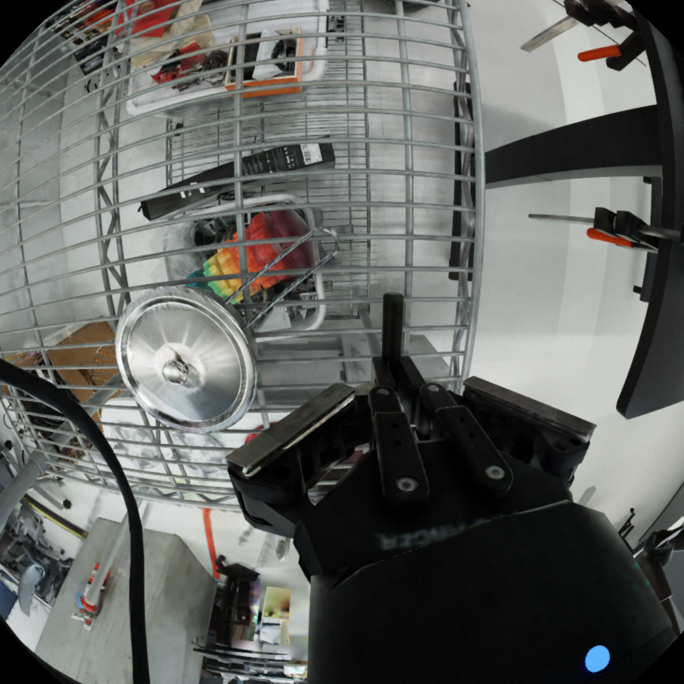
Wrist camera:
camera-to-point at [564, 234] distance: 33.8 inches
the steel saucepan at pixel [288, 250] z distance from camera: 5.7 inches
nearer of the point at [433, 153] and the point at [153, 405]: the point at [153, 405]
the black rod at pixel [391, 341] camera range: 6.1 inches
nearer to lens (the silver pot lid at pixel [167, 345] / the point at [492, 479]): the point at [492, 479]
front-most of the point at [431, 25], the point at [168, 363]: the point at [168, 363]
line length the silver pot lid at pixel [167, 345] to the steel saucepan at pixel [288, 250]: 3.6 inches
